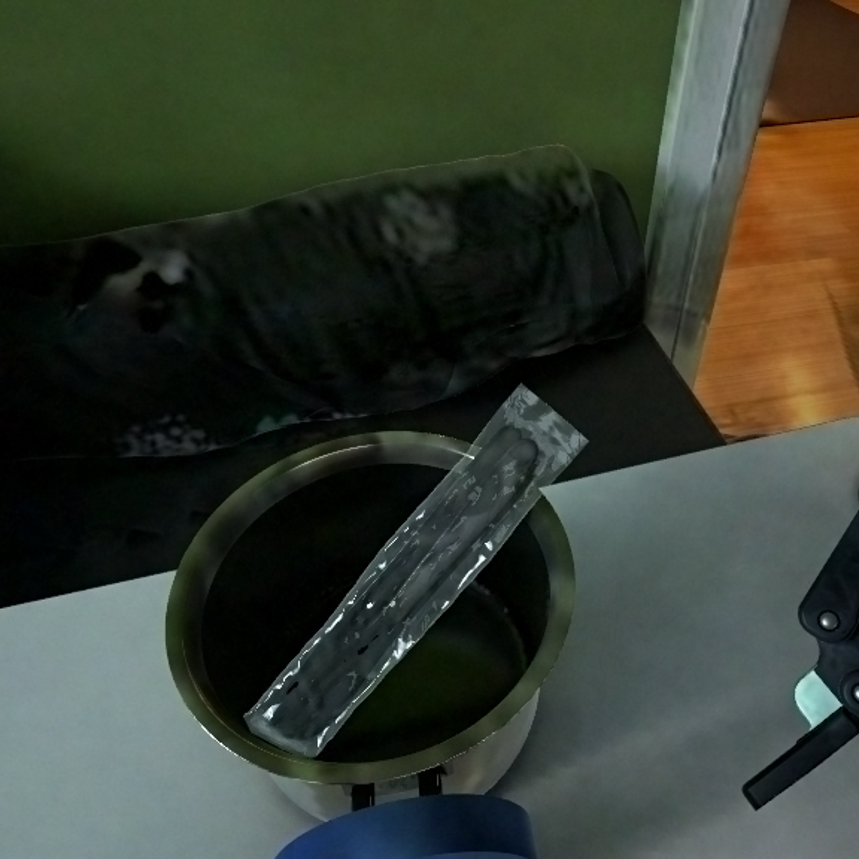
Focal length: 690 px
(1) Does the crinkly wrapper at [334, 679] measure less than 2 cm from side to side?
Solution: Nope.
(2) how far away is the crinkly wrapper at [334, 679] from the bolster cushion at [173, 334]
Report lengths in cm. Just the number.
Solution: 52.0
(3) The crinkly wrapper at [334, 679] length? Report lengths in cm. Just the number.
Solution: 20.4
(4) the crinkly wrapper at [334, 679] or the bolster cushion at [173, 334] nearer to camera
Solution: crinkly wrapper
